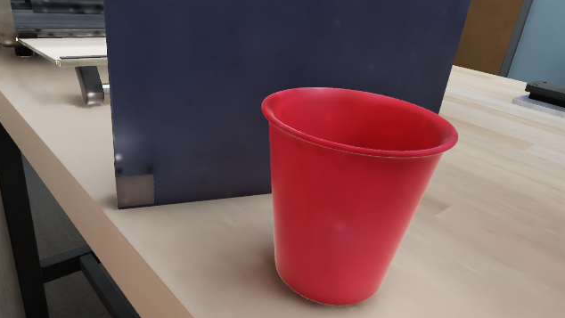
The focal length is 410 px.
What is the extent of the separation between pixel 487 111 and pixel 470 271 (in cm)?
36.2

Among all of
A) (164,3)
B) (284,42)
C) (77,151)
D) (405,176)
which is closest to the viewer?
(405,176)

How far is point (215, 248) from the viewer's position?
205 mm

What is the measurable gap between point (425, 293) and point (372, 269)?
4.3 cm

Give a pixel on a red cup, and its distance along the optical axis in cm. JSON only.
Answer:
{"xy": [385, 148], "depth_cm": 19.8}

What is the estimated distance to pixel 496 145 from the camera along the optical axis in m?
0.399

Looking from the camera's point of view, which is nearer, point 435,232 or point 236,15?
point 236,15

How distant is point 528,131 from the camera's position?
1.493 feet

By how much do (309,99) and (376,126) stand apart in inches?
1.40

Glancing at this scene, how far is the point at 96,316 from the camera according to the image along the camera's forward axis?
112.0 centimetres

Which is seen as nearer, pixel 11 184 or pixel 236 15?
pixel 236 15

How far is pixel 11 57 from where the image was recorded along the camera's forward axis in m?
0.504

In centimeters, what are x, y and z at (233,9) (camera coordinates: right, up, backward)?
(-2.5, 7.5, -20.4)

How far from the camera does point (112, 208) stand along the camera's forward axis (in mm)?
228

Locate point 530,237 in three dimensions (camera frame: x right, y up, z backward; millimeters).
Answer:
(152, -48, -249)

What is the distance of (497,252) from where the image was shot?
230 millimetres

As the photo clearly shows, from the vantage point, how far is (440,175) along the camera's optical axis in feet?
1.043

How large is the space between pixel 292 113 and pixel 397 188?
0.066 metres
